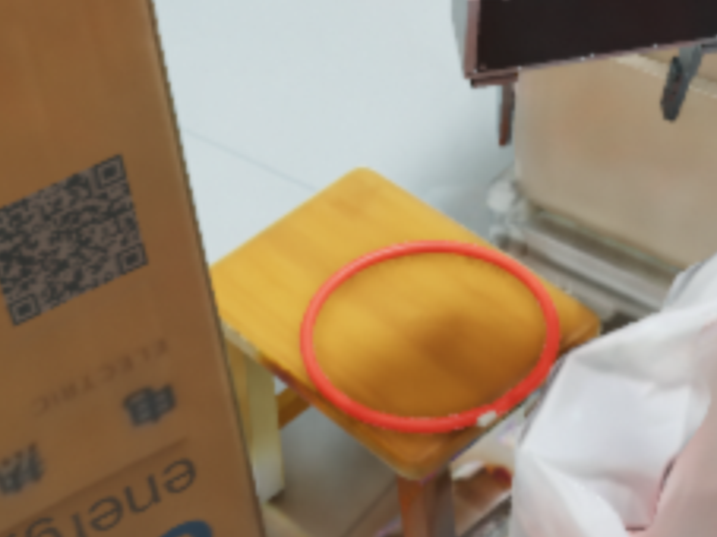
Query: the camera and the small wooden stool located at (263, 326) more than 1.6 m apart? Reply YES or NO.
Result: NO
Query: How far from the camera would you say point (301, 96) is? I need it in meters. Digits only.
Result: 1.666
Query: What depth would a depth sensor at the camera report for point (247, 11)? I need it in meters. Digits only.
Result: 1.778
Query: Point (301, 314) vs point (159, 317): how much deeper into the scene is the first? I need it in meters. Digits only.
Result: 0.231
